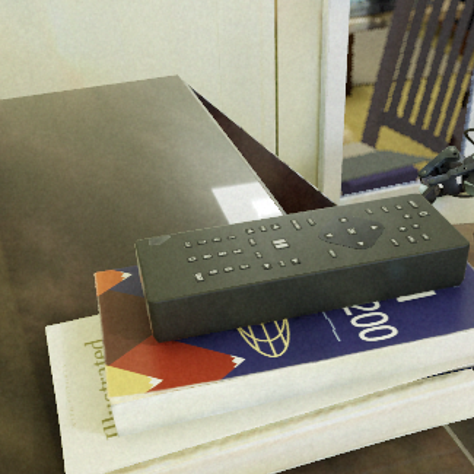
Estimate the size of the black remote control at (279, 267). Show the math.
Real size: about 15.6 cm
Edge pixels: (143, 292), (462, 234)
Size in the image = sqrt((462 - 143)^2 + (292 - 234)^2) = 324 px
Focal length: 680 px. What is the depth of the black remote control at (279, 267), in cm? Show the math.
Depth = focal length * real size / size in the image = 680 * 15.6 / 324 = 32.7 cm
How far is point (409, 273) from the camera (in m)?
0.32
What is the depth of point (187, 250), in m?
0.34
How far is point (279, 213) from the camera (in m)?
0.52
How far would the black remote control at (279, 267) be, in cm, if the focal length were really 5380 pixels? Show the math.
Depth = focal length * real size / size in the image = 5380 * 15.6 / 324 = 259.0 cm
